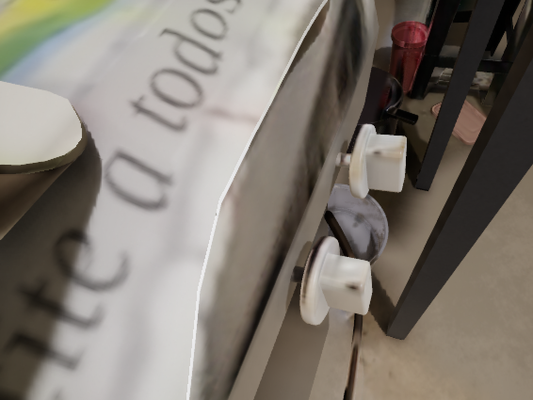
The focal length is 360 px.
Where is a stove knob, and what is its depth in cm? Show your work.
Location: (366, 171)
Edge pixels: (369, 191), (372, 125)
Apparent size = sqrt((372 - 369)^2 + (191 - 125)^2) = 66 px
Actual size ≈ 3.4 cm
Depth = focal length * actual size / apparent size = 360 * 3.4 / 66 = 18.5 cm
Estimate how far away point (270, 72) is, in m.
0.079
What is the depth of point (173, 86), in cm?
6.9
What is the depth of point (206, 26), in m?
0.078
